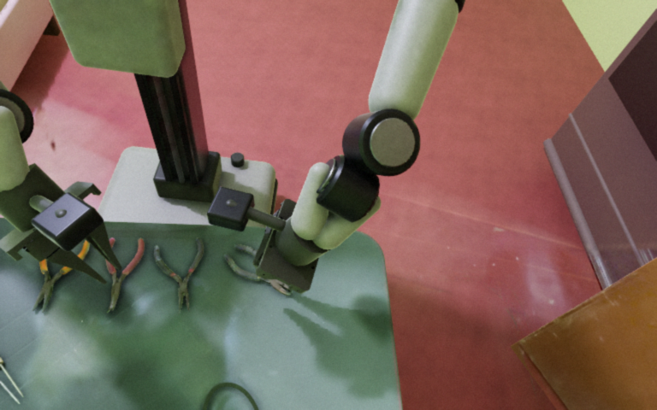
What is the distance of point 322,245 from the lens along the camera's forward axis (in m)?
0.47

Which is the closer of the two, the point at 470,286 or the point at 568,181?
the point at 470,286

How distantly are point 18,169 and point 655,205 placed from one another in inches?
56.39

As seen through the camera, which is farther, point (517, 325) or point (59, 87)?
point (59, 87)

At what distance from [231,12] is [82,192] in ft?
6.20

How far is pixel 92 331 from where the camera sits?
56.1cm

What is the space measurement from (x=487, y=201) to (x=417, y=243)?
0.36 meters

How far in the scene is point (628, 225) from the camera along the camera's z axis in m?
1.28

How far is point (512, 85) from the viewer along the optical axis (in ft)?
6.75

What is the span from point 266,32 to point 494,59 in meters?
1.13

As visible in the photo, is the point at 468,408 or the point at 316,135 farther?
the point at 316,135

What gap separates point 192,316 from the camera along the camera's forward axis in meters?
0.59

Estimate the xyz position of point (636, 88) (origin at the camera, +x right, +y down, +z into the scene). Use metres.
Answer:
(0.899, -0.341, 1.265)

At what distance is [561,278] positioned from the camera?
1.49 m

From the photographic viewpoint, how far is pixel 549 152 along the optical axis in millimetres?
1642

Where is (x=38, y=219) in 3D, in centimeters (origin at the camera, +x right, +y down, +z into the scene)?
(-25.9, 1.3, 38.6)

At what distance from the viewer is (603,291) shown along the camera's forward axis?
3.193 feet
